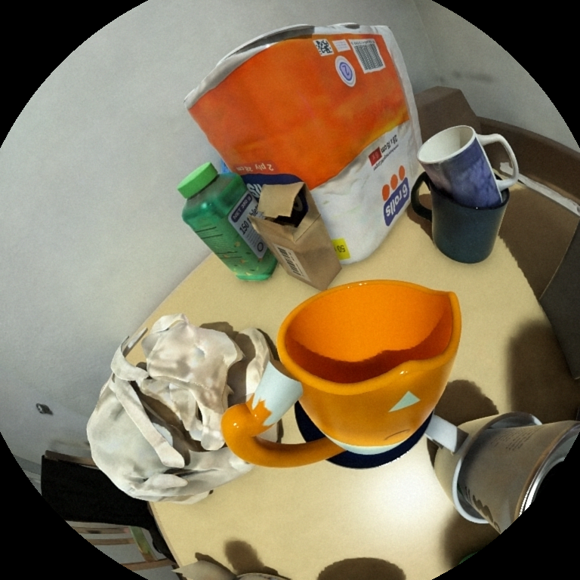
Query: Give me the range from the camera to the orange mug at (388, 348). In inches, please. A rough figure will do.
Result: That's 5 in.
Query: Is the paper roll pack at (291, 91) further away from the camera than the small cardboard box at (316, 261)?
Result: No.
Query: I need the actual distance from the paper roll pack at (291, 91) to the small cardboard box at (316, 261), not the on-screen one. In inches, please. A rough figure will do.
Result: My estimate is 7 in.
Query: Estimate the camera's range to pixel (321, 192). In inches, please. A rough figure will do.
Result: Pixel (321, 192) sits about 9 in away.
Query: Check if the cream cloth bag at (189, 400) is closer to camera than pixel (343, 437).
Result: No.
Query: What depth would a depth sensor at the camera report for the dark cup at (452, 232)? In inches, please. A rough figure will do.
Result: Its depth is about 8 in.
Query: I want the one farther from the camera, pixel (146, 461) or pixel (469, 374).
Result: pixel (469, 374)
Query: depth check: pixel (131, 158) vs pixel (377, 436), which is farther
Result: Pixel (131, 158) is farther.
